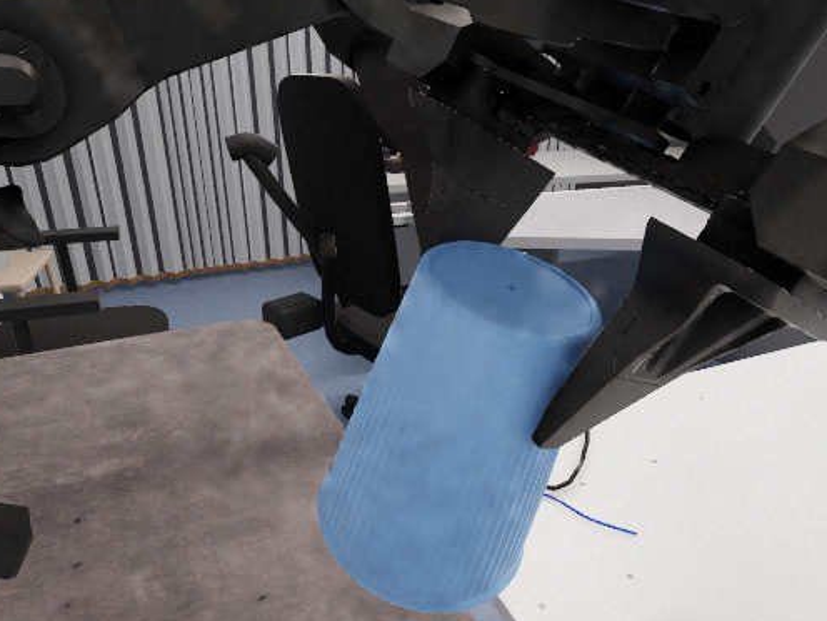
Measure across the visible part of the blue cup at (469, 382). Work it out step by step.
True size ≈ 12.7 cm
Opposite edges: (393, 604), (515, 250)
Size in pixels = √((515 − 393)² + (604 − 250)²) = 374 px
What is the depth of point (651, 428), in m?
0.650
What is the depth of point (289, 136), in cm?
147.2
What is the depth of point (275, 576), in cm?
44.0
